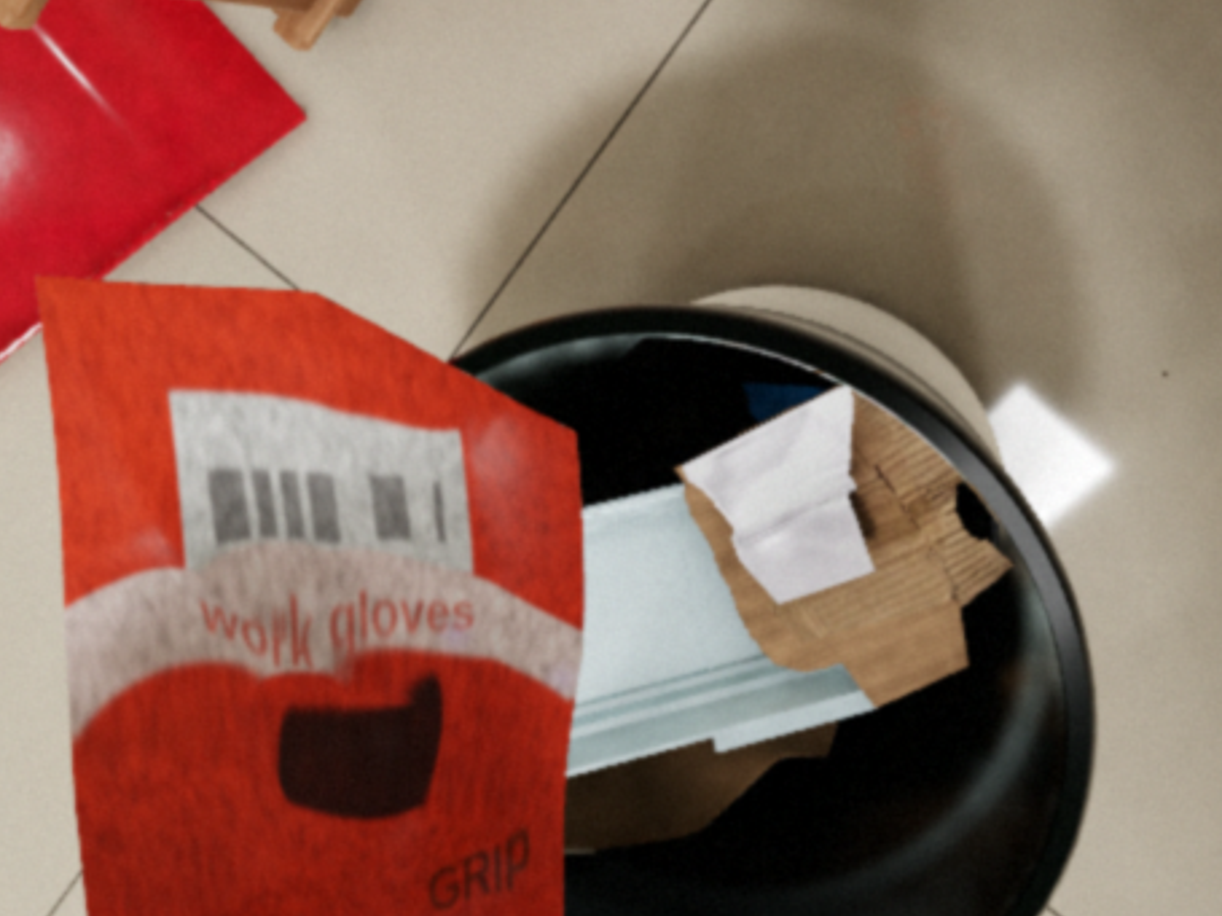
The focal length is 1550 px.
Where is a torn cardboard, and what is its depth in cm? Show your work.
Position in the image: (874, 589)
Opposite edges: (735, 608), (955, 498)
Size in pixels = sqrt((955 - 735)^2 + (608 - 498)^2) = 246 px
Actual size ≈ 9.8 cm
Depth = focal length * actual size / size in pixels = 1550 * 9.8 / 246 = 61.7 cm
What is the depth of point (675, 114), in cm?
72.9
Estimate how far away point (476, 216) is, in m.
0.776
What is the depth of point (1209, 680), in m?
0.709
